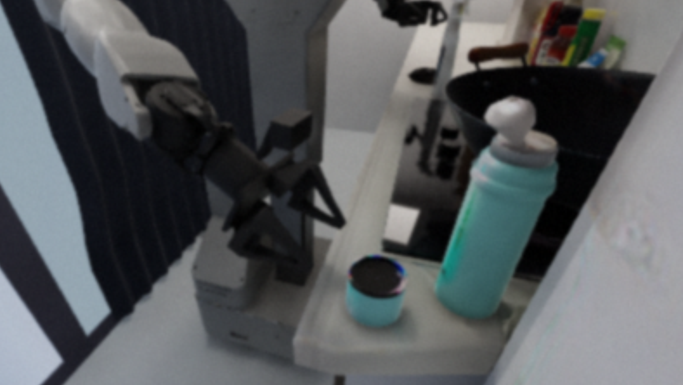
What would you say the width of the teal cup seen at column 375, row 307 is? 6.0 centimetres.
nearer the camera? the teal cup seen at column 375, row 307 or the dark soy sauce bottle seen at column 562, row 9 The teal cup.
